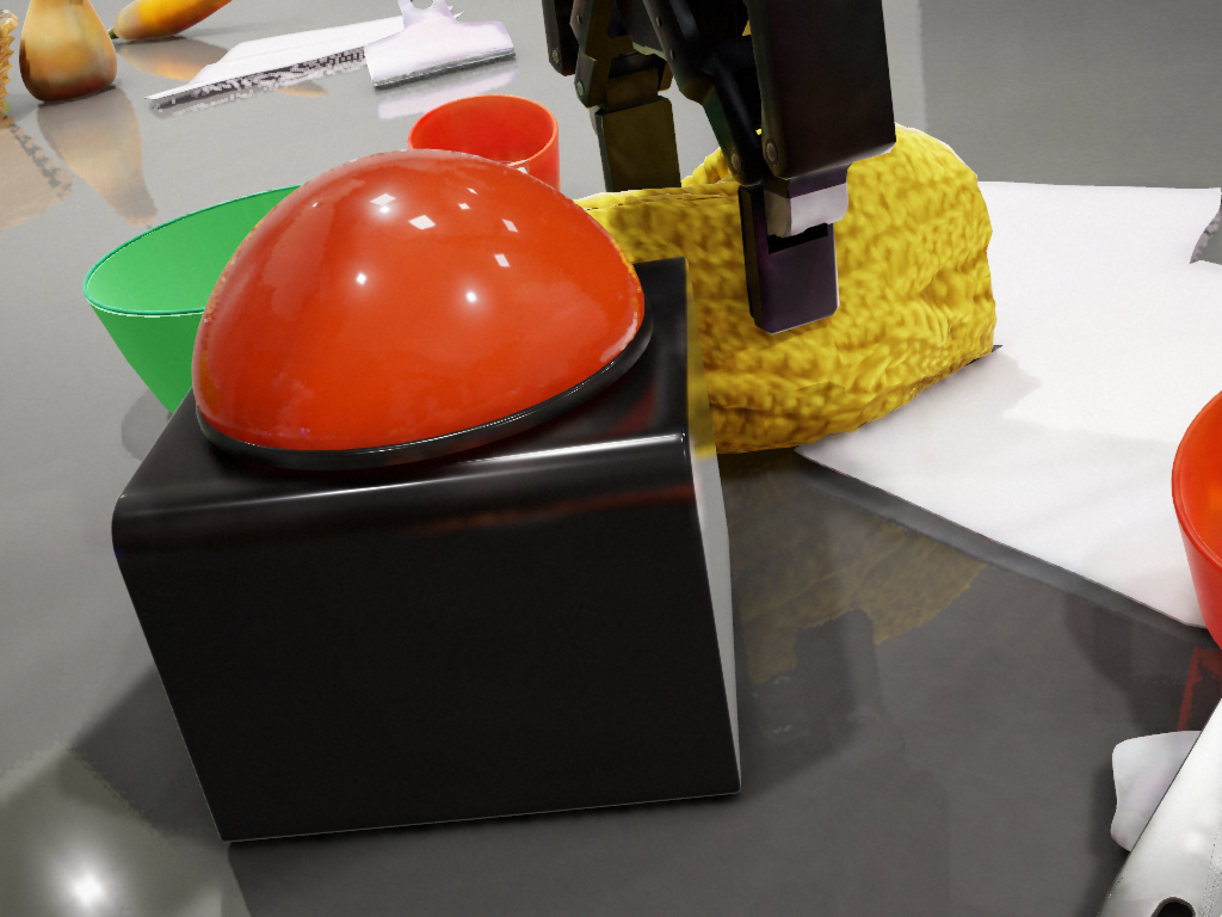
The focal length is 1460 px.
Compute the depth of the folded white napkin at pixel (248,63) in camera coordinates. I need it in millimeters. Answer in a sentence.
It's 991mm away.
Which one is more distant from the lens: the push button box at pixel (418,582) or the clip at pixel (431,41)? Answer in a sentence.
My answer is the clip.
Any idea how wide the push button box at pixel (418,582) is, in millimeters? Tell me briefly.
The push button box at pixel (418,582): about 109mm.
